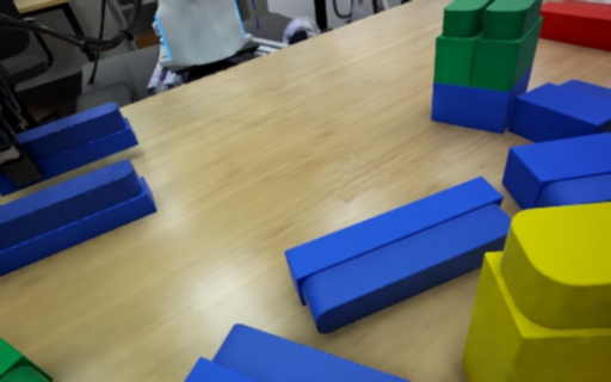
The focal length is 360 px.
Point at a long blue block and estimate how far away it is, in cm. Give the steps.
Location: (112, 136)
Opposite edges: (51, 121), (70, 170)
Size in the image = sqrt((70 - 51)^2 + (170 - 121)^2) = 53 px
Real size: about 4.9 cm
Distance from the camera = focal length * real size / size in the image = 360 * 4.9 / 53 = 33.3 cm
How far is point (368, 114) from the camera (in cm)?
37.3
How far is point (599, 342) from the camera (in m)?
0.099
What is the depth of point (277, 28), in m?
0.989
